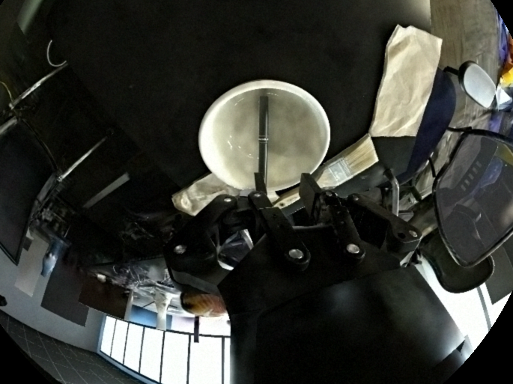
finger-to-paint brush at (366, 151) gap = 177 mm
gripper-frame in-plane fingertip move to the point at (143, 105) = Left: 159 mm, up: 66 mm
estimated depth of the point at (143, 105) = 227 mm
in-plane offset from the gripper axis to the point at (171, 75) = Left: 113 mm, up: 98 mm
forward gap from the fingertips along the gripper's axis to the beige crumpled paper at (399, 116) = 81 mm
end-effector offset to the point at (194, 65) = Left: 85 mm, up: 108 mm, forward: 71 mm
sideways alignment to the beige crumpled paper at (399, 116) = Right: 195 mm
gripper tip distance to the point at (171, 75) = 167 mm
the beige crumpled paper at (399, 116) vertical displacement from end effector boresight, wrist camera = Up: 60 mm
